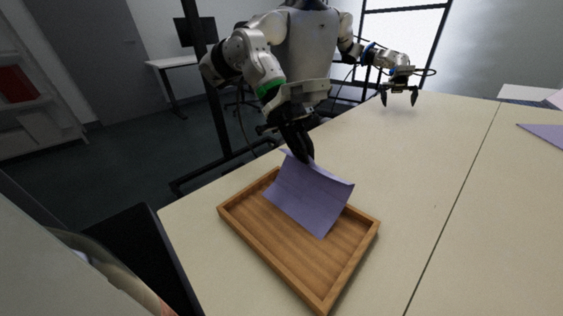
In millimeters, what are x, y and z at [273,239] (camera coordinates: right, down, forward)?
(-12, 131, 306)

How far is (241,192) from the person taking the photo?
14.68 inches

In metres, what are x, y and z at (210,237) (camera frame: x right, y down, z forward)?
(-0.120, 0.135, 0.325)

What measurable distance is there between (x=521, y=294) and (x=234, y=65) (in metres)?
0.521

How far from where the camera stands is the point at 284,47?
0.541 meters

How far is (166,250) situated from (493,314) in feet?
1.591

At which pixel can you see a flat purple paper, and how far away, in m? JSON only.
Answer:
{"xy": [553, 136], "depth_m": 0.509}

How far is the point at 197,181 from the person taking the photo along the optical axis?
1639 millimetres

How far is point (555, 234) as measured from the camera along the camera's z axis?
11.58 inches

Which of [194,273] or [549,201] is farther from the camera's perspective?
[549,201]

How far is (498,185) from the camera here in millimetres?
383

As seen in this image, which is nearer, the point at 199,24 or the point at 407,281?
the point at 407,281

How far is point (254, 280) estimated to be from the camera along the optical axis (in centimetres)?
26.7

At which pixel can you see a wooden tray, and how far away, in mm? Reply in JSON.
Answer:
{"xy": [349, 267], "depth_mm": 250}

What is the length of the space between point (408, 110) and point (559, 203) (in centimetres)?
45.8

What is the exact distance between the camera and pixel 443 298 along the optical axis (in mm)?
237

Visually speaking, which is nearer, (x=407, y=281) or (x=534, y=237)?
(x=407, y=281)

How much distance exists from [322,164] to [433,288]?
11.39 inches

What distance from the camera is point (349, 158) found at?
48.8 centimetres
